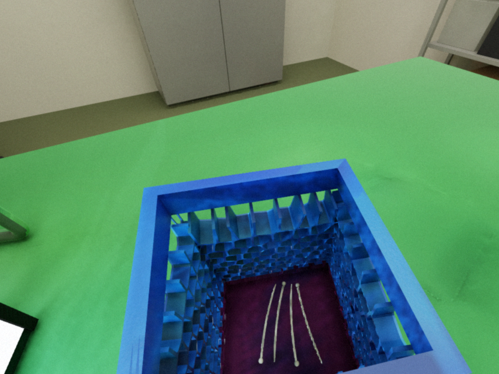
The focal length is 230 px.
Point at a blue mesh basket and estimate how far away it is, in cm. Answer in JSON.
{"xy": [229, 276], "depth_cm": 21.7}
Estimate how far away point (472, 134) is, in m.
0.452
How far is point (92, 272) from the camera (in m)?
0.260
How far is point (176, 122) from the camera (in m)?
0.487
